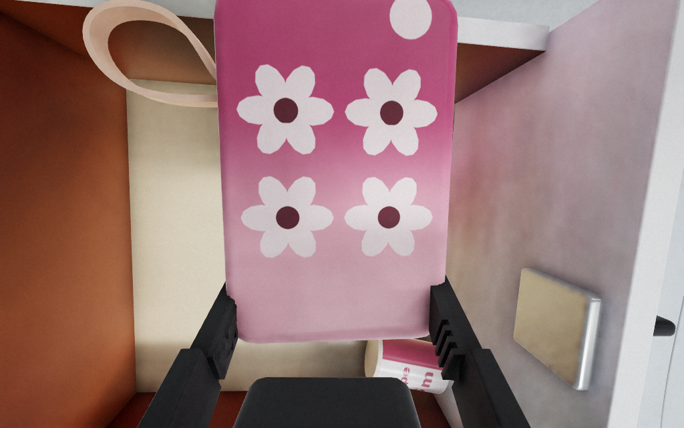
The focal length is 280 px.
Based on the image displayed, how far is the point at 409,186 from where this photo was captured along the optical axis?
0.100 metres

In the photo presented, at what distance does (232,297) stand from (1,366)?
0.149 metres

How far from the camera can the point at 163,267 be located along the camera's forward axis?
9.55 inches

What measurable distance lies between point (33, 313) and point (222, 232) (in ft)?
0.387

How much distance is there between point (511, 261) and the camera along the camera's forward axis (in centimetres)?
16.8

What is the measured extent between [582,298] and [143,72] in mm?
303

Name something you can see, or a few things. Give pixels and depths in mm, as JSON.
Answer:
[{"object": "pink case", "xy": [364, 255], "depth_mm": 102}]

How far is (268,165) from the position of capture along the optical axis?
0.096 meters

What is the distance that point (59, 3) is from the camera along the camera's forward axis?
0.127 m

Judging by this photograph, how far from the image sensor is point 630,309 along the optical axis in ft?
0.343

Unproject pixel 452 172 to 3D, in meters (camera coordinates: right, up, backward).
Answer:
(0.099, 0.037, -0.248)

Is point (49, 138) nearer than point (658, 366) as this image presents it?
Yes

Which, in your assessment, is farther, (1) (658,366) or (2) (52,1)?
(1) (658,366)

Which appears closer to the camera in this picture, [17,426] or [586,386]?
[586,386]

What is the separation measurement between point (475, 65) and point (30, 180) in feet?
0.871

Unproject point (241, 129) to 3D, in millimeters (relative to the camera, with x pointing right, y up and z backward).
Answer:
(-34, 29, -94)

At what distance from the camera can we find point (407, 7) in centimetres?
9.3

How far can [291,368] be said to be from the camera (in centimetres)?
26.3
